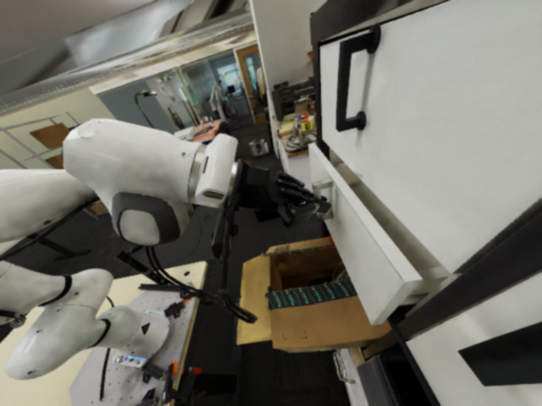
what depth is the surface at <483, 370> at about 9.0 cm
The surface at <102, 320> or the surface at <406, 349>: which one is nearer the camera? the surface at <406, 349>
how far away is the surface at <55, 342> from the camera in this shot about 37.8 cm
